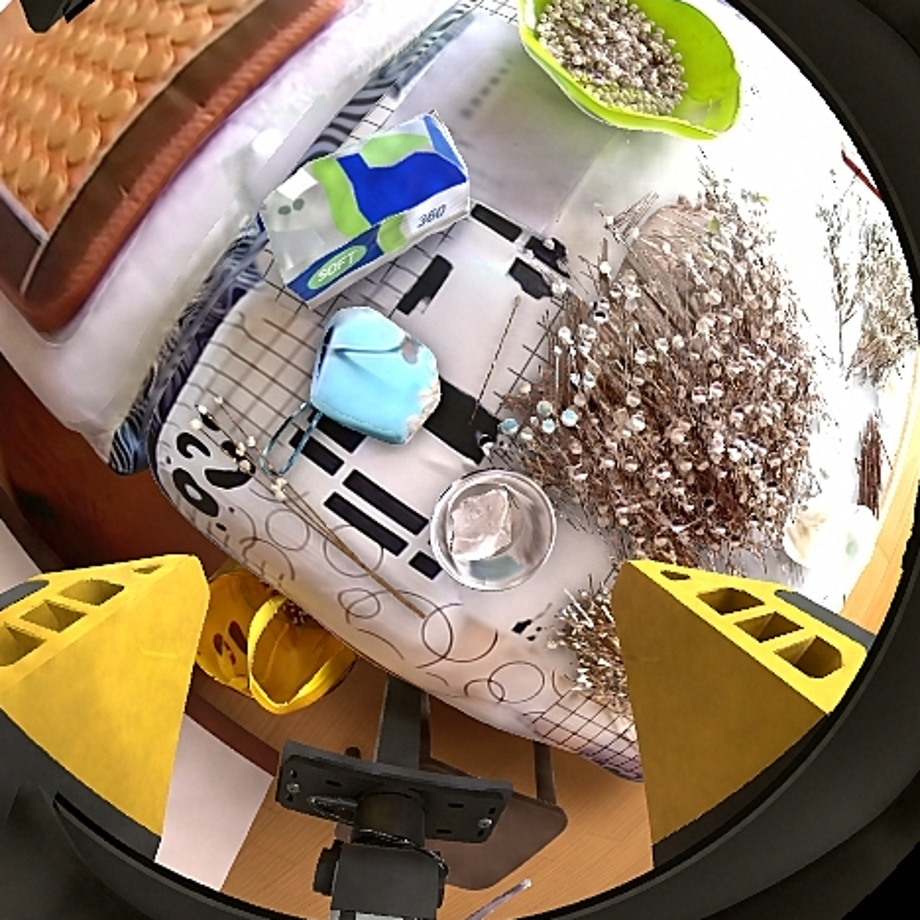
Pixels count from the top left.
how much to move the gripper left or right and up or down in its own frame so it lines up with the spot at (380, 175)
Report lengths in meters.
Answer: left 0.020 m; up 0.097 m
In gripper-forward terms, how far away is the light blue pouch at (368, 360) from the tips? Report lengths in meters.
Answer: approximately 0.233 m
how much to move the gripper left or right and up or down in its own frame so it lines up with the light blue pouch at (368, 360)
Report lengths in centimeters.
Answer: left 3.0 cm; down 2.8 cm
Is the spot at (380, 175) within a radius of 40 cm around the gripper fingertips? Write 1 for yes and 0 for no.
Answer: 1
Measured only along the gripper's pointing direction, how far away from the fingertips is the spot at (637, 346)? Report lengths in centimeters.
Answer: approximately 20.8 cm
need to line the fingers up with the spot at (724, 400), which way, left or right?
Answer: right
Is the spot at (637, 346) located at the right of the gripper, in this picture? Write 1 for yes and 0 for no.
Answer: 1
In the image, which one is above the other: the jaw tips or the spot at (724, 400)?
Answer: the spot at (724, 400)
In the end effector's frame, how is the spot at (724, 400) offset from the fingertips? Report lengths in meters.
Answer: right 0.212 m; down 0.030 m; forward 0.172 m
